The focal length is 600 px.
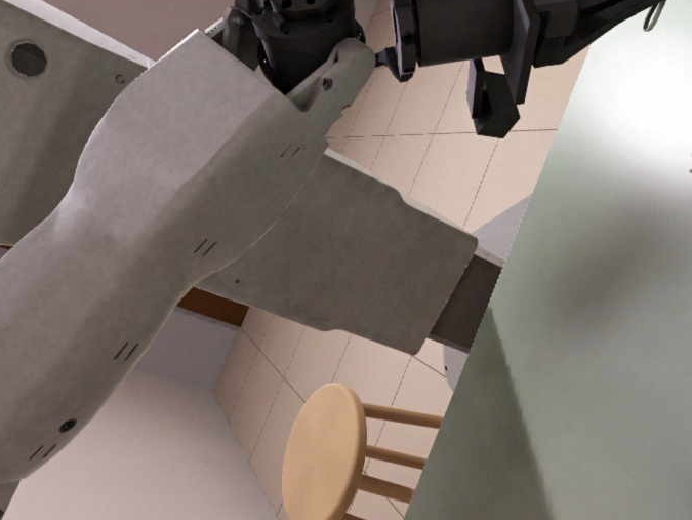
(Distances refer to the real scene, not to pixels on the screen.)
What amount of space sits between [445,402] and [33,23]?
5.055 ft

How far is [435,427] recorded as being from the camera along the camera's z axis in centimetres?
149.5

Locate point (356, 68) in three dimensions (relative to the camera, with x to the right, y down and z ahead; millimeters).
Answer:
(6, -112, 338)

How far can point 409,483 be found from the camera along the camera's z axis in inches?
69.95

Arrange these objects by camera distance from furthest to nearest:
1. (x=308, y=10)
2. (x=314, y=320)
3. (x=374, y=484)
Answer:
1. (x=374, y=484)
2. (x=314, y=320)
3. (x=308, y=10)

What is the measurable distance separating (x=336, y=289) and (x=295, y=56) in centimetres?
36.4

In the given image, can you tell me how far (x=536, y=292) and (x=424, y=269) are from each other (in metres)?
0.158

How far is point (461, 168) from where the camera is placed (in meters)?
2.098

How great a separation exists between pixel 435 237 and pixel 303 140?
1.196ft

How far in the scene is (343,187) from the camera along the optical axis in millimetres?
627

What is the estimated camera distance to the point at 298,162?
35.8cm

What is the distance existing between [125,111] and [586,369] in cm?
39.8

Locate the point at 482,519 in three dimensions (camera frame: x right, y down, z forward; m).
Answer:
(0.117, 0.221, 0.535)

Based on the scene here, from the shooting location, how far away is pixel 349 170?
0.624 metres

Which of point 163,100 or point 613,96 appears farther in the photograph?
point 613,96

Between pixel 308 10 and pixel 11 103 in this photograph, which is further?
pixel 11 103

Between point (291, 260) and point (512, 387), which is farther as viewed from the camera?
point (291, 260)

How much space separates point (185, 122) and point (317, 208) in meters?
0.312

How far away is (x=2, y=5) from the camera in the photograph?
0.426 m

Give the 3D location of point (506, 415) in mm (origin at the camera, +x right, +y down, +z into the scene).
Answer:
(144, 138, 550)

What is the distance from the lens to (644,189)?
0.501 metres

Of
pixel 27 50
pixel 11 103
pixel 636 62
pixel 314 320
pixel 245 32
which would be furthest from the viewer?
pixel 314 320

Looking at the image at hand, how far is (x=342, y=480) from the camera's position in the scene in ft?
4.098
